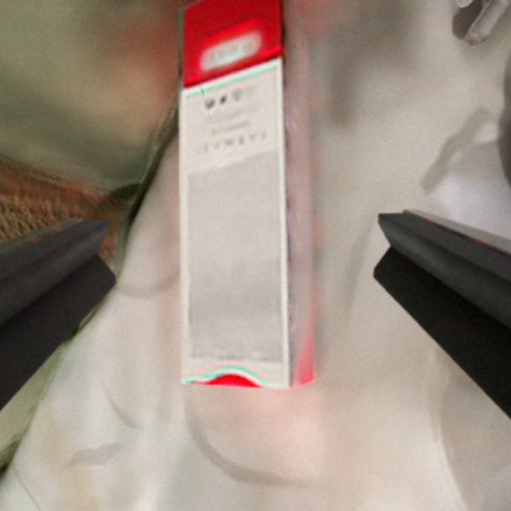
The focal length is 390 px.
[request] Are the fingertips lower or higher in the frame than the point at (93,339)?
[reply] higher
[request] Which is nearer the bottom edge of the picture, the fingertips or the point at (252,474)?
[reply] the point at (252,474)
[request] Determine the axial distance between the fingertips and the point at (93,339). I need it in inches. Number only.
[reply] 5.3
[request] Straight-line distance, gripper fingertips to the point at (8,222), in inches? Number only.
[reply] 6.6
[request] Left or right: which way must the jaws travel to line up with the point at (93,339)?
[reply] left
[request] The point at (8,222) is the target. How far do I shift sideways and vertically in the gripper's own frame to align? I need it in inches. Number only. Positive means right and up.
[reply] [-5.3, -0.5]
